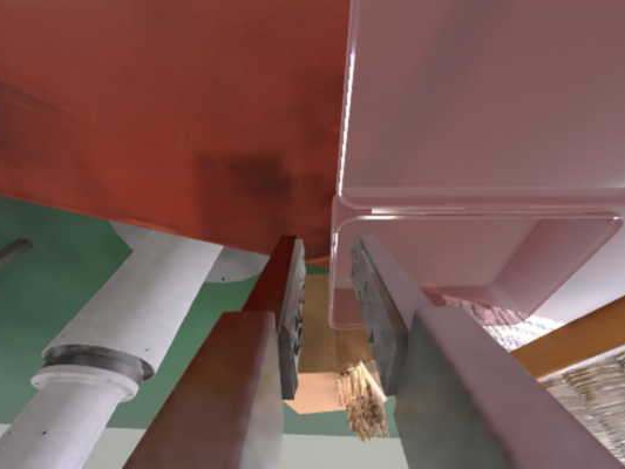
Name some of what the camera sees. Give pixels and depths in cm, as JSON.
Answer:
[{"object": "wooden rack", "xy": [583, 341], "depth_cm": 12.4}, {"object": "wooden racks", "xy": [374, 395], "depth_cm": 96.7}]

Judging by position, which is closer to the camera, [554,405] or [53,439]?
[554,405]

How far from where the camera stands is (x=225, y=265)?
847mm

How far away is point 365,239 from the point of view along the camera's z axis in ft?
0.217

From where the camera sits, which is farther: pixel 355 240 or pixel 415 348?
pixel 355 240

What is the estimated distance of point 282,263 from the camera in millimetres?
54

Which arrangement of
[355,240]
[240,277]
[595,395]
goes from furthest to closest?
[240,277]
[595,395]
[355,240]

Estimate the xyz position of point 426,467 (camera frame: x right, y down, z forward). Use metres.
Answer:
(0.015, 0.031, 0.028)

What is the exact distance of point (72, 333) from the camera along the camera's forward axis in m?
0.364

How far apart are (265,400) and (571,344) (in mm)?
202

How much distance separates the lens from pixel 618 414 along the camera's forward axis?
10.9 cm

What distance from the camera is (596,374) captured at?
0.122 metres

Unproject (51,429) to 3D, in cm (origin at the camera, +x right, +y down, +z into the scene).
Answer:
(-33.1, 25.2, 30.1)

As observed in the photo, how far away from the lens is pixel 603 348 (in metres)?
0.116

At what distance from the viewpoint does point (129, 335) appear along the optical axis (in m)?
0.383

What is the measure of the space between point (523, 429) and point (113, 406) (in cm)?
53.9

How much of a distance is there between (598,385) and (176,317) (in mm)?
570

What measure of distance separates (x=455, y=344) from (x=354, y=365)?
95.4 centimetres
